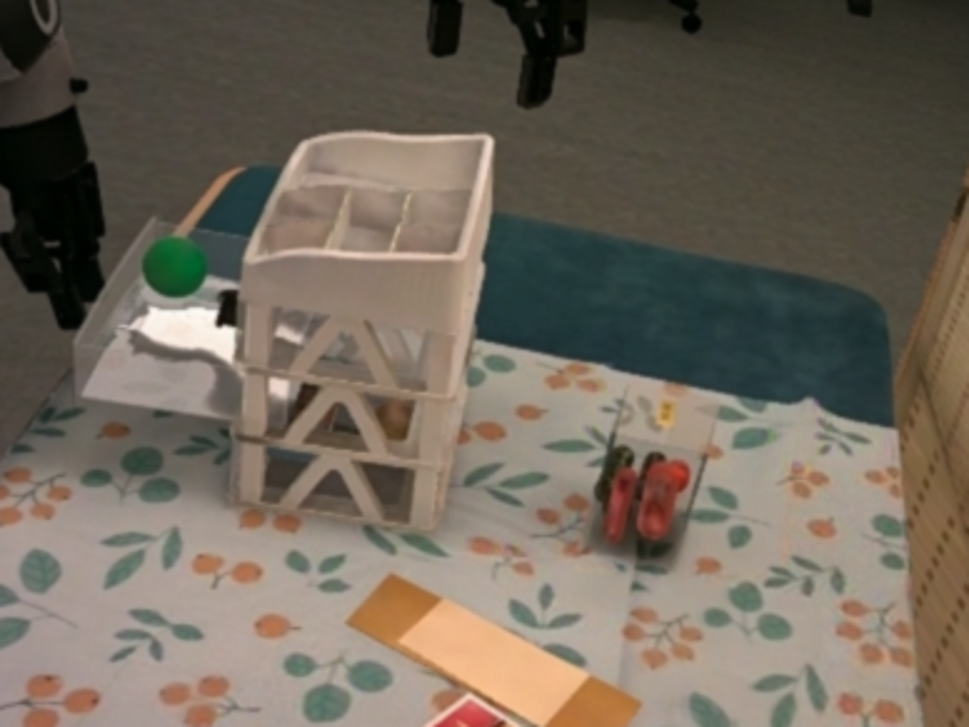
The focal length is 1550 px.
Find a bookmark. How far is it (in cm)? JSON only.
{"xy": [593, 715], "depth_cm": 107.2}
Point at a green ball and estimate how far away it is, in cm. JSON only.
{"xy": [178, 263], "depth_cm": 124.5}
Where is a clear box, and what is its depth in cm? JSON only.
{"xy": [628, 503], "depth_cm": 119.4}
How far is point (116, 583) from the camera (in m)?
1.089
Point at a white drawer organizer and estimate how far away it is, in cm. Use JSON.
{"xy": [313, 291], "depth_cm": 108.0}
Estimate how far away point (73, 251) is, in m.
1.163
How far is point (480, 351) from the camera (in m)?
1.436
